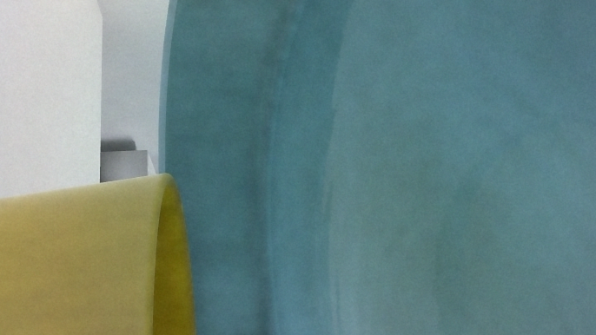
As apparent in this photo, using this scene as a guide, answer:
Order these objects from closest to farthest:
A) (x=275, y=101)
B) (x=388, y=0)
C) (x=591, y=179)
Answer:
(x=591, y=179) → (x=388, y=0) → (x=275, y=101)

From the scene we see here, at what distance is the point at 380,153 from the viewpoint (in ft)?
0.56

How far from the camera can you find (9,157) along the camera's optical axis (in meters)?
0.40

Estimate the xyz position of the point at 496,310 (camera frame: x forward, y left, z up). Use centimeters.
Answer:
(14.3, -2.8, -2.0)

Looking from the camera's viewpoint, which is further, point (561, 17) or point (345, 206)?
point (345, 206)

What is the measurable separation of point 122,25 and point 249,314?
45.6 cm

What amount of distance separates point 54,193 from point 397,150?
2.11 inches

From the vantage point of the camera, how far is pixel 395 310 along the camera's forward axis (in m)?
0.17

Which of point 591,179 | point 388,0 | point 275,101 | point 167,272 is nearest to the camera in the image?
point 591,179

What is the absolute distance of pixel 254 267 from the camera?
228mm

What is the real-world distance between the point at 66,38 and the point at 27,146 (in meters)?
0.11

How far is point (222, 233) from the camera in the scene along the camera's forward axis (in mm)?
226

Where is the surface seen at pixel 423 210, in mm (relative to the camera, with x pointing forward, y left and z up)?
(158, -19, -7)

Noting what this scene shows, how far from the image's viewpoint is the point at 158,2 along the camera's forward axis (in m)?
0.63

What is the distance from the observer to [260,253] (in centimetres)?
22.7

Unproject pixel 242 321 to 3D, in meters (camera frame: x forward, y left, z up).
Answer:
(0.230, 0.012, -0.034)

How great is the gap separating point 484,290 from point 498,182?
0.02 meters

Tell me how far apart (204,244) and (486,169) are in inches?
3.94

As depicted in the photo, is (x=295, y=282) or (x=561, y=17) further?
(x=295, y=282)

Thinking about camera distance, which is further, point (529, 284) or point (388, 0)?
point (388, 0)

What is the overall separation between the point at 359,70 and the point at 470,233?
0.128 feet

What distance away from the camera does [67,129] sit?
516mm

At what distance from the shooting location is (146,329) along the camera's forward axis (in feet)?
0.40
